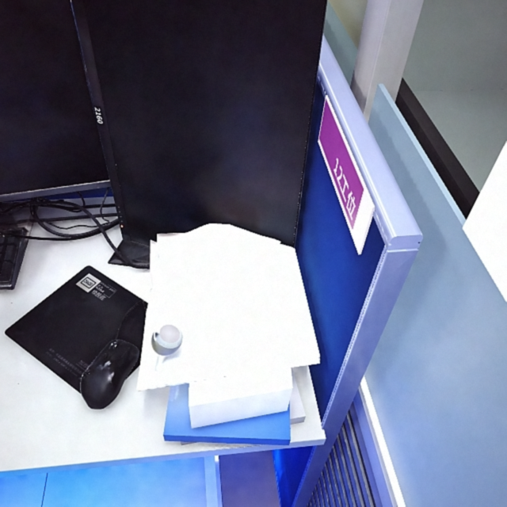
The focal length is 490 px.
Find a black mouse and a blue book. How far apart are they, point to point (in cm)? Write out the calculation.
Black mouse: at (116, 370), depth ≈ 80.3 cm
Blue book: at (257, 433), depth ≈ 73.3 cm
Difference across the image ≈ 24.4 cm
Depth difference = 80.3 - 73.3 = 7.0 cm
Straight-line distance = sqrt(difference across the image^2 + depth difference^2) = sqrt(24.4^2 + 7.0^2) = 25.4 cm
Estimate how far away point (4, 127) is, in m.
0.821
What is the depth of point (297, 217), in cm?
82.6
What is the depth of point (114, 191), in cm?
93.0
